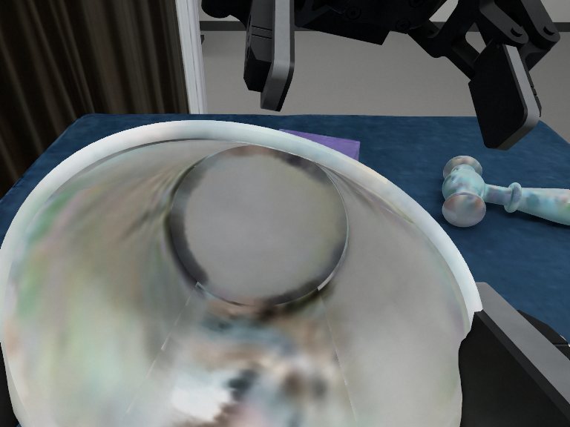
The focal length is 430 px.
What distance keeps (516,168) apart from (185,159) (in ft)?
1.465

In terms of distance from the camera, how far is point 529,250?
35.6 centimetres

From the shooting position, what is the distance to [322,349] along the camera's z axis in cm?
11.7

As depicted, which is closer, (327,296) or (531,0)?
(327,296)

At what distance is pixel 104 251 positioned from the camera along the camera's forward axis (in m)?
0.097

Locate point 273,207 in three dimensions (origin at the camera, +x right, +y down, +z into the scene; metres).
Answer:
(-0.004, -0.002, 0.138)

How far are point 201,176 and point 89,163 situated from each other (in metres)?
0.075

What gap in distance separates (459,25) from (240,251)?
0.136m

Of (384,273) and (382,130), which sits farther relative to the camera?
(382,130)

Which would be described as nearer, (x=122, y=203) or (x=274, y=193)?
(x=122, y=203)

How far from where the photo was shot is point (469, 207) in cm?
36.4

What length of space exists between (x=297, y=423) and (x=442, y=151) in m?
0.446

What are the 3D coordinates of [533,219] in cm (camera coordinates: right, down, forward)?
(22.5, 0.5, 39.0)

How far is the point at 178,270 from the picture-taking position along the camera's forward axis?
13.9cm

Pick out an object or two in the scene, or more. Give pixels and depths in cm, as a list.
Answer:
- toy hammer [472,194]: 36.0 cm

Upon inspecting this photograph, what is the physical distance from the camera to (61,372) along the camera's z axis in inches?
3.20

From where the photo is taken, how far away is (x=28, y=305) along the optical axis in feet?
0.239

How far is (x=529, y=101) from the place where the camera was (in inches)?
6.19
